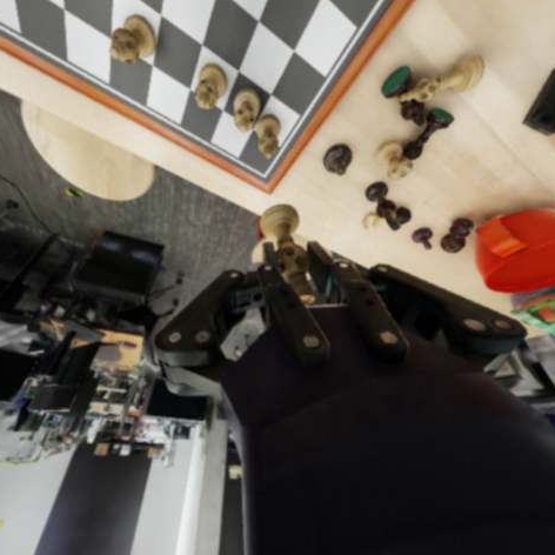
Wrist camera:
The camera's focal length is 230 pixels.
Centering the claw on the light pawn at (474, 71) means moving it 18.9 centimeters right and 12.8 centimeters up.
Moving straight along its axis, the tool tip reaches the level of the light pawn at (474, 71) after 12.8 centimeters.
